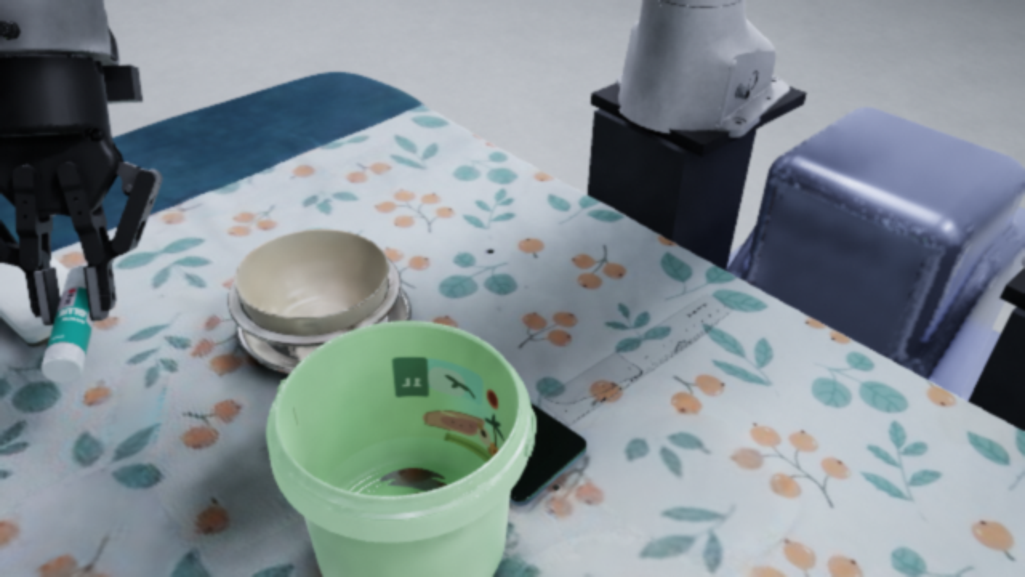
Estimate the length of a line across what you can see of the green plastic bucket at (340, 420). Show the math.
Actual size ≈ 14.0 cm
Edges: (269, 448), (533, 448)
Apparent size = 533 − 269 = 264 px
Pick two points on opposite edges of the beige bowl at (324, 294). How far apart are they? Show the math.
Actual size ≈ 11.6 cm
Edges: (233, 282), (387, 282)
Apparent size = 387 − 233 = 154 px
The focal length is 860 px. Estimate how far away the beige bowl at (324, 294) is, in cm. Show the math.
Distance = focal length × actual size / apparent size = 860 × 11.6 / 154 = 64.8 cm
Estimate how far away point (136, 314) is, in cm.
71.5
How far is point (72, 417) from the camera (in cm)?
62.3
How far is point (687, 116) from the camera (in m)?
0.958
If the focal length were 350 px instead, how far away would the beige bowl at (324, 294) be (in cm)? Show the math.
Distance = focal length × actual size / apparent size = 350 × 11.6 / 154 = 26.4 cm
